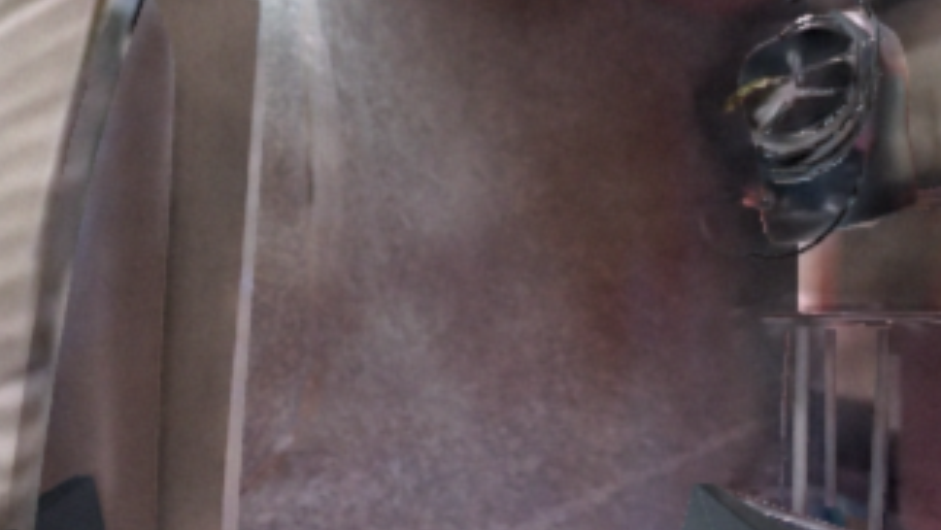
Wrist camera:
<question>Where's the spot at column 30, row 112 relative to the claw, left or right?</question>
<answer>Left, that's it.</answer>
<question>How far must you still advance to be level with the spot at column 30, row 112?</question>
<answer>Approx. 1.3cm.</answer>
